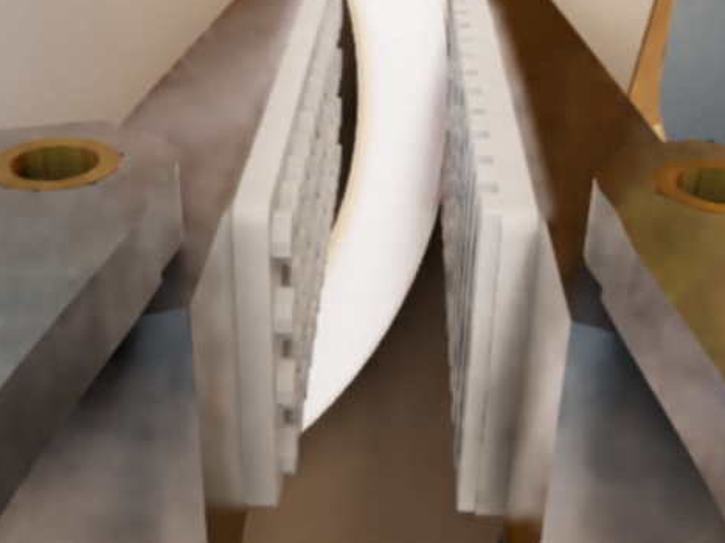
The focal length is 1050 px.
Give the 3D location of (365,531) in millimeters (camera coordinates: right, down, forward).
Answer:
(0, 33, 132)

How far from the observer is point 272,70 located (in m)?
0.075

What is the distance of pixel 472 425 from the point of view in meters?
0.064

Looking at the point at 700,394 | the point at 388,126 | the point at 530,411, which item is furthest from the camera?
the point at 388,126

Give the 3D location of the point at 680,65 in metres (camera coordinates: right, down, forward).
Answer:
(0.187, -0.121, 0.613)

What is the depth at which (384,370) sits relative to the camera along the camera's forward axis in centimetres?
12.8

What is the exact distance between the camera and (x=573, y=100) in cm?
7.0

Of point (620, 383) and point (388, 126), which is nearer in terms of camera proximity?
point (620, 383)

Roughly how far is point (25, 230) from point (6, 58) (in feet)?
0.292

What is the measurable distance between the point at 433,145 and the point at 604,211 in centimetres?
5.8

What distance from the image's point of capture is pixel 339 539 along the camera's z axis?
133 millimetres

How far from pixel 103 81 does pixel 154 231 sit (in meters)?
0.083

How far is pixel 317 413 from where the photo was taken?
0.108m

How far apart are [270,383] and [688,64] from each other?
23.57 inches

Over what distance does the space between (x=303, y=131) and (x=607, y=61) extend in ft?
0.194

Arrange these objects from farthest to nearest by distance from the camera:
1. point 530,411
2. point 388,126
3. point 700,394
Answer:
point 388,126
point 530,411
point 700,394

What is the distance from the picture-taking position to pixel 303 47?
0.269 ft

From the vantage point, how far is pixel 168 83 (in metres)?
0.071

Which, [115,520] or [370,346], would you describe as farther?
[370,346]

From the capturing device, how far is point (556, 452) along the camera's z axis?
4.9 cm

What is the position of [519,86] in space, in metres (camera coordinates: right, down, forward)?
(0.011, -0.013, 0.072)

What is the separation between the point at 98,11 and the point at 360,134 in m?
0.039

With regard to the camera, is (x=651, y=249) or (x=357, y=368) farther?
(x=357, y=368)
